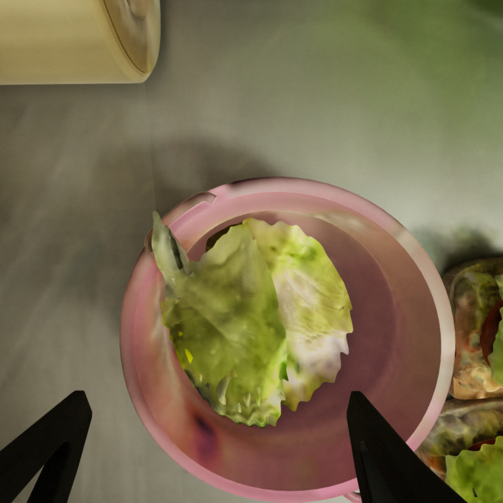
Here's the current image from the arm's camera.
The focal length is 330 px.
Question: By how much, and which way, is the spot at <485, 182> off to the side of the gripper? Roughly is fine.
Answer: right by 17 cm

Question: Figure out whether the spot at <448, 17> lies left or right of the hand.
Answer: right

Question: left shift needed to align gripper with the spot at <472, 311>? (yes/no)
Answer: no

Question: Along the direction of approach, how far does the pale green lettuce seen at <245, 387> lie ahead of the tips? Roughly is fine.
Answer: around 5 cm

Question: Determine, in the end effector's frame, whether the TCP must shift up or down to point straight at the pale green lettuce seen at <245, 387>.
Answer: down

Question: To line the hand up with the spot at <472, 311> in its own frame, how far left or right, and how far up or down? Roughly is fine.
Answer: right by 15 cm; down by 4 cm

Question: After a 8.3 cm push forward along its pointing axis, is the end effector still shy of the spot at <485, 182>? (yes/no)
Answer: yes

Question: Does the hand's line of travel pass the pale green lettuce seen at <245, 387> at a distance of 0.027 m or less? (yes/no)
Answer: no

